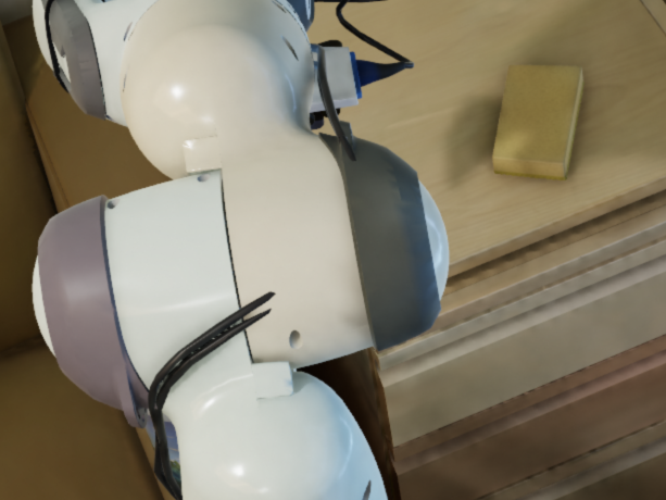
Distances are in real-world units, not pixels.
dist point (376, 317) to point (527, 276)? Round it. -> 1.0m
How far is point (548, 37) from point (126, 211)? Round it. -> 1.2m
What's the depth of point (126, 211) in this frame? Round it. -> 1.4m
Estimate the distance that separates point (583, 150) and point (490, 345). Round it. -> 0.2m
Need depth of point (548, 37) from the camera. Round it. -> 2.5m
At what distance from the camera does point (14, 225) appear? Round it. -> 2.6m
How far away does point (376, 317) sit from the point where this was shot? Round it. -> 1.4m
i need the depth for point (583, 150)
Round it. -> 2.4m
